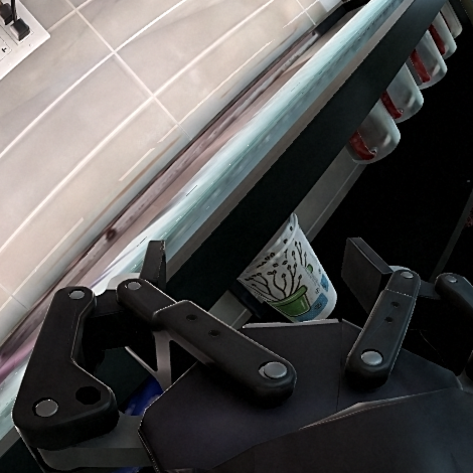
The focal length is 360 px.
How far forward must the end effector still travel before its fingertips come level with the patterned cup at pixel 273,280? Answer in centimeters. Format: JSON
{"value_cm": 11.5}

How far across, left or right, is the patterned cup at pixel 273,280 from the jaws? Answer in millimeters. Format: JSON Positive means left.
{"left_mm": -40}

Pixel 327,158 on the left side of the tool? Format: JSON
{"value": false}

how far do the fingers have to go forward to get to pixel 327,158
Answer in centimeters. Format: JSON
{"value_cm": 14.7}

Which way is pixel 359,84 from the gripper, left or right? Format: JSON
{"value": "right"}

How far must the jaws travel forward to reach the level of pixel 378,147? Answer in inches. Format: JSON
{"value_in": 10.5}

